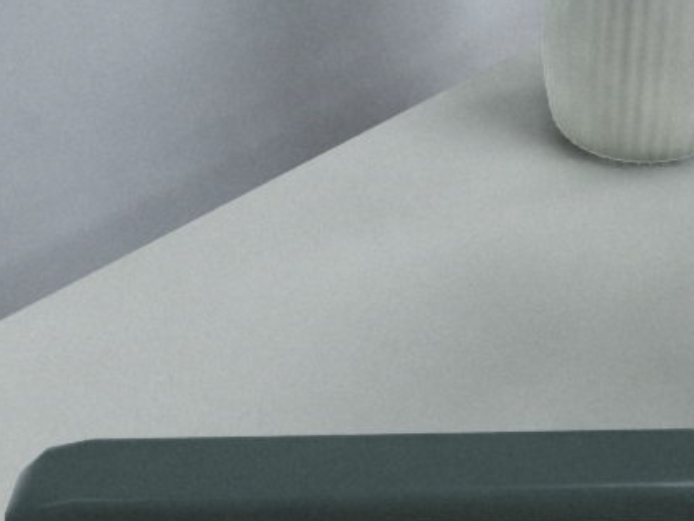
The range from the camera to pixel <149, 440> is 100 mm.
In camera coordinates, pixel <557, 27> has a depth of 421 mm.
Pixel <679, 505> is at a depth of 92 mm.
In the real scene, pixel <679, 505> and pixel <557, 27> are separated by 356 mm, point to point.
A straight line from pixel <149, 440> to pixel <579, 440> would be 44 mm long.
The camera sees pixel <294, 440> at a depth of 99 mm.
